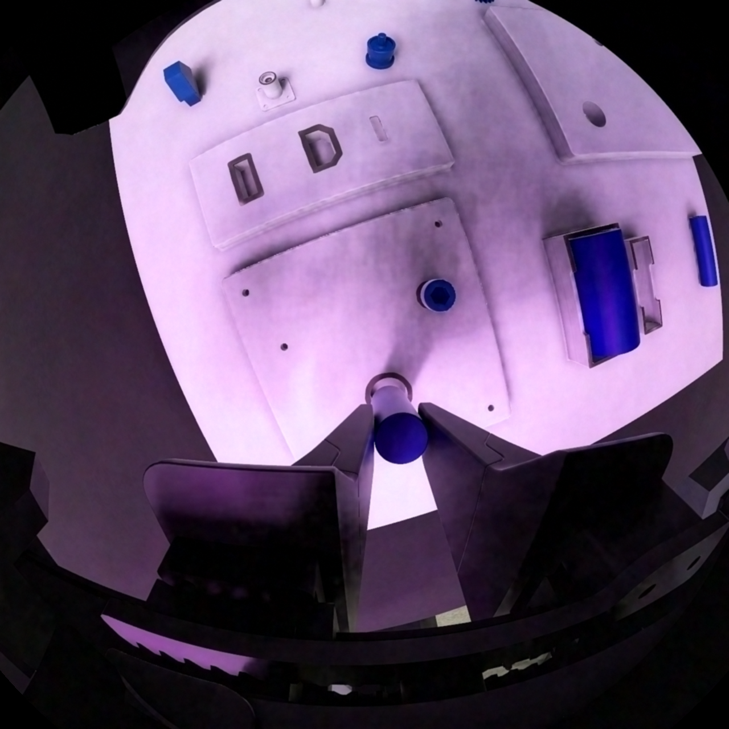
1. the camera and the blue small plug at (185, 84) more than 10 in apart?
No
2. What's the range from the camera to the small blue stepped cylinder at (376, 53) (inches)? Digits only.
4.2
3. Now find how far the small blue stepped cylinder at (376, 53) is from the small blue fastener at (432, 290). Give it in inches. Digits only.
4.8
4. Say the depth of point (639, 126). Give it in inches. Digits only.
4.2
5. What's the straight distance from the blue peg at (402, 421) over to the large blue cylinder at (594, 250) (inches)? Digits only.
4.5
6. Work out how much farther the large blue cylinder at (594, 250) lies from the camera than the blue peg at (402, 421) does. Give it in inches. Digits only.
0.8
7. I want to know how far the small blue fastener at (432, 290) is from the camera. Give it in inches. Digits only.
4.7
8. Estimate the real-world distance between the blue small plug at (185, 84) and point (639, 126). Give it in inches. Digits only.
9.9
